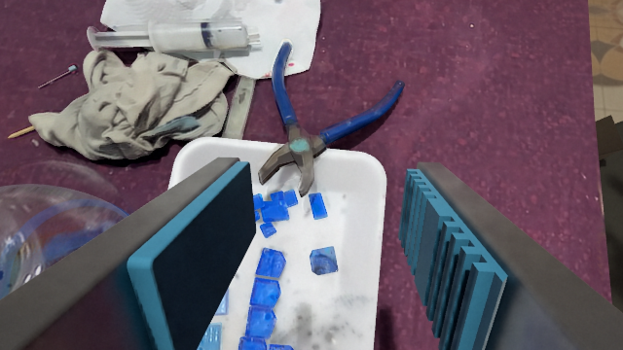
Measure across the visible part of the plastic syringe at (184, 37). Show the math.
Actual span ≈ 13.1 cm
Endpoints: (86, 34), (248, 39)
Apparent span = √((248 − 86)² + (39 − 34)²) = 162 px
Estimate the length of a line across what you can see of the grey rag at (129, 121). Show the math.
Actual span ≈ 8.0 cm
Endpoints: (128, 159), (132, 63)
Apparent span = √((132 − 128)² + (159 − 63)²) = 96 px
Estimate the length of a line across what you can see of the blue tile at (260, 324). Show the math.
Actual span ≈ 2.1 cm
Endpoints: (259, 339), (263, 308)
Apparent span = √((263 − 259)² + (339 − 308)²) = 31 px
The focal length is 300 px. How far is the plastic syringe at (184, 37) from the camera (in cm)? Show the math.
Distance from the camera = focal length × actual span ÷ apparent span = 300 × 13.1 ÷ 162 = 24.3 cm
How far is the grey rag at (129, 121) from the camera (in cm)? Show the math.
Distance from the camera = focal length × actual span ÷ apparent span = 300 × 8.0 ÷ 96 = 25.0 cm
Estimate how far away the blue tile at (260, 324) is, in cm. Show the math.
Distance from the camera = focal length × actual span ÷ apparent span = 300 × 2.1 ÷ 31 = 20.3 cm
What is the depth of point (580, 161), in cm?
24.7
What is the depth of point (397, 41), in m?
0.28
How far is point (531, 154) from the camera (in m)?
0.25
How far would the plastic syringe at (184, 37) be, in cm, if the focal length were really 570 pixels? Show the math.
Distance from the camera = focal length × actual span ÷ apparent span = 570 × 13.1 ÷ 162 = 46.1 cm
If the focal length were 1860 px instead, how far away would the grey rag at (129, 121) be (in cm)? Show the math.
Distance from the camera = focal length × actual span ÷ apparent span = 1860 × 8.0 ÷ 96 = 155.0 cm
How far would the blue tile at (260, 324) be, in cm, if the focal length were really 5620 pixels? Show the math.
Distance from the camera = focal length × actual span ÷ apparent span = 5620 × 2.1 ÷ 31 = 380.7 cm
